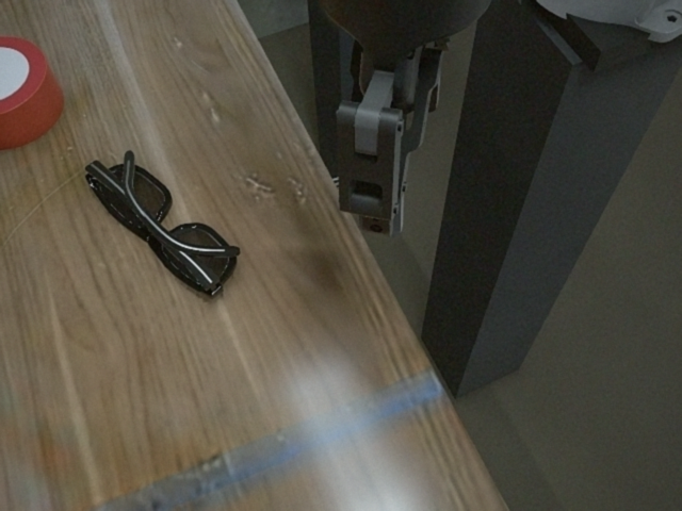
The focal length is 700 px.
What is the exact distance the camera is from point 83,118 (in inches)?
22.42

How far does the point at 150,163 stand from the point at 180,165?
0.078 ft

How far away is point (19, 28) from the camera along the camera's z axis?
0.624 meters

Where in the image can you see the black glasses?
[184, 243]

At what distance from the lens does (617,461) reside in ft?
4.172

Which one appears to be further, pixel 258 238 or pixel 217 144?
pixel 217 144

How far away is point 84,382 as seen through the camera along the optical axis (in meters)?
0.457

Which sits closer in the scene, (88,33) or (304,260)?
(304,260)

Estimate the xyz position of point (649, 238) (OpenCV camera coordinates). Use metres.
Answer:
(0.658, -0.035, 1.502)

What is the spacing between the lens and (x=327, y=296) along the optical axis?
0.483 metres

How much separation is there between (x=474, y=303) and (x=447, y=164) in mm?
648

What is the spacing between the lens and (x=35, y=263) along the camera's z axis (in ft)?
1.649

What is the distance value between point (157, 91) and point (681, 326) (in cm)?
119.7

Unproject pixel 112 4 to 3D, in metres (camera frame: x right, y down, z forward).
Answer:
(-0.207, -0.227, 0.637)

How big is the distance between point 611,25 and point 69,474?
20.64 inches

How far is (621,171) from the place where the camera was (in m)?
0.808

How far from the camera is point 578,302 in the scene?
1.432m

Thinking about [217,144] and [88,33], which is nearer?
[217,144]
